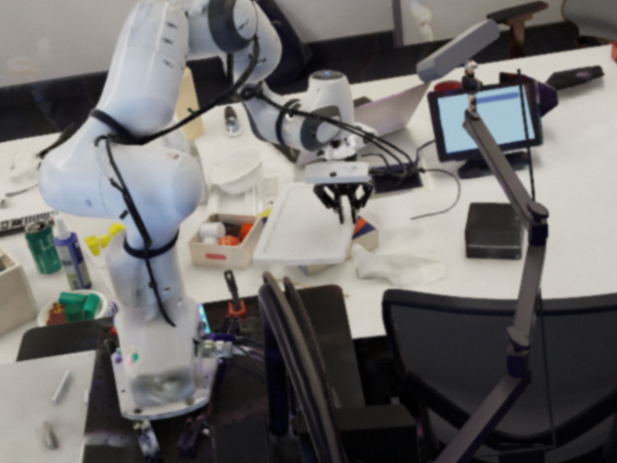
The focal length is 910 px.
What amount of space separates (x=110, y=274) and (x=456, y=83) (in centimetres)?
135.8

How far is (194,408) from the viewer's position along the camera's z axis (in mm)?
1397

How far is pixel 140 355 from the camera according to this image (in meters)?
1.394

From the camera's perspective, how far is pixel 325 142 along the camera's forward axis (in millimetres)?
1800

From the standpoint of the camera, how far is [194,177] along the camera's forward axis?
1284 mm

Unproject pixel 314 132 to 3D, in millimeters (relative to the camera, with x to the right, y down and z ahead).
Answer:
(11, -193, 1772)

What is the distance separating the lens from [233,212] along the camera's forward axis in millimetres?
2226

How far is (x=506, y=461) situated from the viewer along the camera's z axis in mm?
1595

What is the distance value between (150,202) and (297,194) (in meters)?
0.915

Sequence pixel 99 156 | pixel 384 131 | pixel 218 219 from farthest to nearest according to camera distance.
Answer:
pixel 384 131 > pixel 218 219 > pixel 99 156

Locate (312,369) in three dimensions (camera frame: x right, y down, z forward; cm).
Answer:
(0.4, 15.7, 103.7)

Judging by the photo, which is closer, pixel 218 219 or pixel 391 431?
pixel 391 431

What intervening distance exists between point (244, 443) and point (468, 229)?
822 millimetres

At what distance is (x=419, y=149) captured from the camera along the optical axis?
93.02 inches

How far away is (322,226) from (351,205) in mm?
88

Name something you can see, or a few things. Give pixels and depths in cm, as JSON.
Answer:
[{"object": "crumpled tissue", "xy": [379, 265], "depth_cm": 192.7}, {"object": "black box", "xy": [482, 225], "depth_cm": 194.3}]

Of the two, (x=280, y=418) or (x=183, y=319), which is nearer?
(x=280, y=418)

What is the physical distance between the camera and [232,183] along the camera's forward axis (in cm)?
223.6
